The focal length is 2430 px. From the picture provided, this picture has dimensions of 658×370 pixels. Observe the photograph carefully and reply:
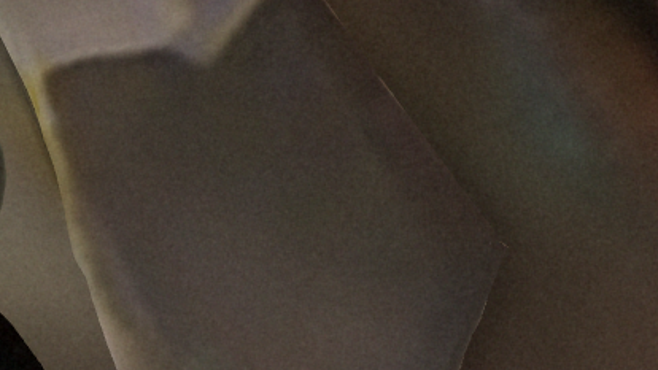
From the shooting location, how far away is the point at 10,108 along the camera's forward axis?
0.474 meters

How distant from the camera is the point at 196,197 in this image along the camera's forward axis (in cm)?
47.0

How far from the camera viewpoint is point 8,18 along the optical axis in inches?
18.62

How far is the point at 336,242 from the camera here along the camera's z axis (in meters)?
0.467

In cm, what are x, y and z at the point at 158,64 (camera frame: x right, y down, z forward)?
(-3.3, -2.3, 46.9)

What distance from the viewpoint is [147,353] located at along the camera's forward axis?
18.49 inches

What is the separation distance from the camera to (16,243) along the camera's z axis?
1.546 feet

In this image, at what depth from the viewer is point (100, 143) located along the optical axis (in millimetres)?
472

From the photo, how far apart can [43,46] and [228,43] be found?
0.036 metres

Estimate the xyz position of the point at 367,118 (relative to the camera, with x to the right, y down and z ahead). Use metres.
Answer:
(0.007, -0.013, 0.466)

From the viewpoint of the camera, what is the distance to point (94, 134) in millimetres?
472

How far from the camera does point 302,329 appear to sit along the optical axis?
46.8 cm

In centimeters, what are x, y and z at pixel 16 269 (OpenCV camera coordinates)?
(-6.0, 1.6, 47.1)
